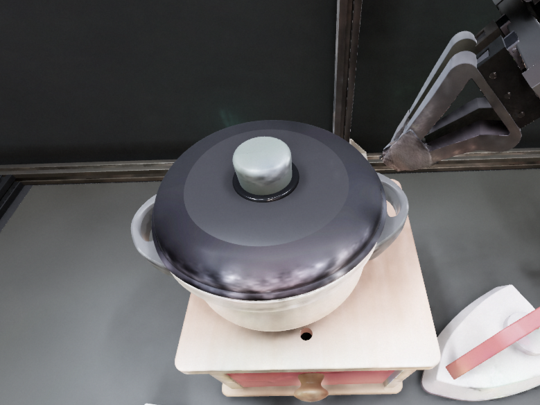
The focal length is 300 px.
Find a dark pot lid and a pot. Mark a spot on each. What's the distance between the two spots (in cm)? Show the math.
Dark pot lid: pixel (307, 206), depth ≈ 13.9 cm
Pot: pixel (259, 320), depth ≈ 15.0 cm
Offset across the image ≈ 6.1 cm
Depth offset = 15.0 − 13.9 = 1.1 cm
Distance = √(offset across the image² + depth offset²) = √(6.1² + 1.1²) = 6.2 cm
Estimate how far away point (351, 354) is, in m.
0.171
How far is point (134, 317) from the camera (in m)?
0.299
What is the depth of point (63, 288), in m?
0.318
